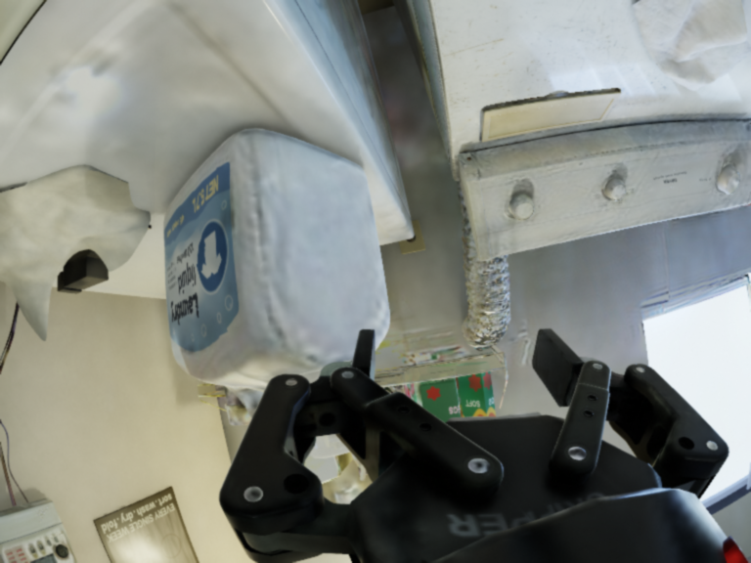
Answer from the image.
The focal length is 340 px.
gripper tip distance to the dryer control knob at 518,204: 40.4 cm
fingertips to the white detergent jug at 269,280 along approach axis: 5.2 cm
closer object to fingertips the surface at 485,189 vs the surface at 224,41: the surface at 224,41
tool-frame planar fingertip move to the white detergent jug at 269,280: left: 11.2 cm and up: 1.4 cm
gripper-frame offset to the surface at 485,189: right: 11.5 cm, up: 6.8 cm and forward: 37.7 cm
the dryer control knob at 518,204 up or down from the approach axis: up
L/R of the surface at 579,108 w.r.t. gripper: right
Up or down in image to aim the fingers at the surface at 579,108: up
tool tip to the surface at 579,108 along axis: 31.1 cm
